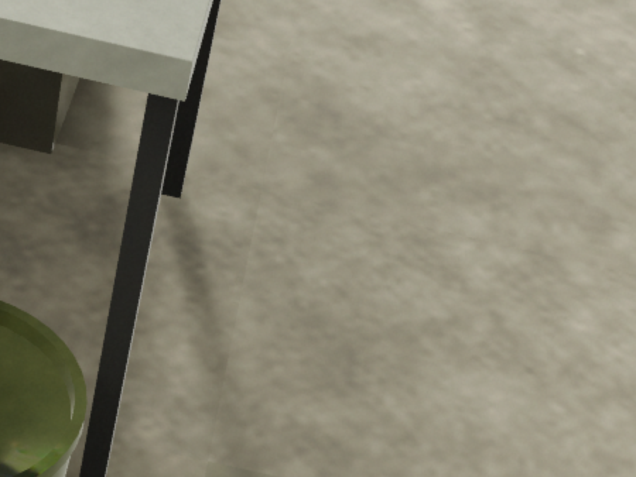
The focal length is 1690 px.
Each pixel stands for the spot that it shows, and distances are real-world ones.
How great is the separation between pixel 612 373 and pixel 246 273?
742mm

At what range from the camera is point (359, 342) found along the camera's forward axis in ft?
10.605

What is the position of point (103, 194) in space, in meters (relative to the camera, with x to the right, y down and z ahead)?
(-0.433, -0.090, 3.417)

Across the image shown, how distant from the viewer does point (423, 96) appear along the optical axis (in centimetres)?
394.9

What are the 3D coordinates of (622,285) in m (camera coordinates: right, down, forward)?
(0.635, 0.099, 3.548)

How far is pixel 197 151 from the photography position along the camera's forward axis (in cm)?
359.6

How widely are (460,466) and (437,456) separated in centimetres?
4.4

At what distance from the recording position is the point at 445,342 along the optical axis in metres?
3.286

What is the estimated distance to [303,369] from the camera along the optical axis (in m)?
3.140

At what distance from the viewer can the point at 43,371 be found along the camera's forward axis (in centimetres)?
253.3

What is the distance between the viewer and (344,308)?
10.827 feet

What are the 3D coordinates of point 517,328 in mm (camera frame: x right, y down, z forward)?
(396, 178, 3367)

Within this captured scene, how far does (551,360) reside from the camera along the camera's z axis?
3312 mm

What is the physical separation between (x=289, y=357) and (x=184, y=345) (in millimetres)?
198

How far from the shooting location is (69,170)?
11.332 feet

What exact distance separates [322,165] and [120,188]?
466mm

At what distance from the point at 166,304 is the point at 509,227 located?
82.7cm

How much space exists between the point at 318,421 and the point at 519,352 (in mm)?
487
